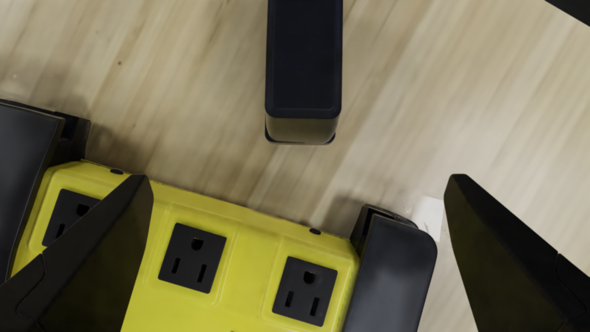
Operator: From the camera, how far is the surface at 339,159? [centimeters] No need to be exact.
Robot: About 25 cm from the camera.
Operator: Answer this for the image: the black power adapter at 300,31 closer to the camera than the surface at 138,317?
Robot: Yes.
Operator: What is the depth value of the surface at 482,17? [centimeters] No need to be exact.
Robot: Maybe 24 cm.
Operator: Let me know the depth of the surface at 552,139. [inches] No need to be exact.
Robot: Maybe 10 in.
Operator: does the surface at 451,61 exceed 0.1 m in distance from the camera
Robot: Yes.
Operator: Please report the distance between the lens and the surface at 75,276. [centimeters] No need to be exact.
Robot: Looks like 9 cm.
